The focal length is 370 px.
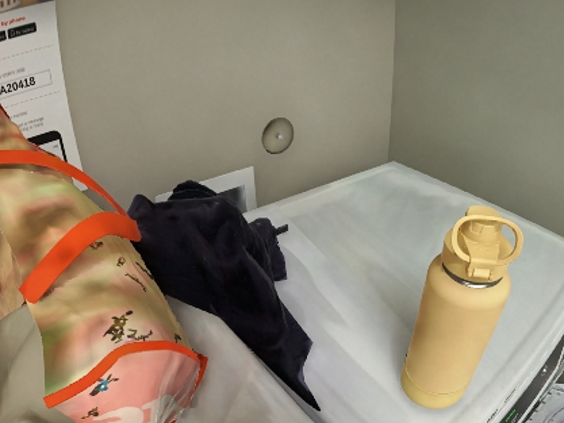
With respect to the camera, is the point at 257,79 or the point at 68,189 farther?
the point at 257,79

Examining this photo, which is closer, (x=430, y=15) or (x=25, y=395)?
(x=25, y=395)

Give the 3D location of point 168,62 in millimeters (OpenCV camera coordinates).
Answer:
(-254, -324, 743)

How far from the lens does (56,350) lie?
260mm

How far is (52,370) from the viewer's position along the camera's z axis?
0.811ft

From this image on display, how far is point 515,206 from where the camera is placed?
3.018 feet

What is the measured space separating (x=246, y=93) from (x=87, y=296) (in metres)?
0.683

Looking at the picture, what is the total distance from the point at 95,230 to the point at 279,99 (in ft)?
2.310

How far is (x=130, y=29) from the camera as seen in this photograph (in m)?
0.662

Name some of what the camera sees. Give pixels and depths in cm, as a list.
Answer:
- yellow water bottle (447, 316): 32.2 cm
- patterned bag (22, 210): 38.2 cm
- dark clothing (191, 252): 55.4 cm

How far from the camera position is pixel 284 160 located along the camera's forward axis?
1.043 m

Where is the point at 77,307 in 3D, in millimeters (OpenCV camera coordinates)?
(-196, 91, 309)

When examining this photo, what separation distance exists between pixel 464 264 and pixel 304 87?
79.2cm

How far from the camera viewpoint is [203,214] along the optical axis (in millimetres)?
547

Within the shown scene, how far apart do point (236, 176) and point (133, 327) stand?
67.8cm

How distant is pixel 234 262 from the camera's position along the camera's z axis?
525 mm

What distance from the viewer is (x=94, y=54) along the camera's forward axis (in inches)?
25.27

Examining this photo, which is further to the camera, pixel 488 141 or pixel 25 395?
pixel 488 141
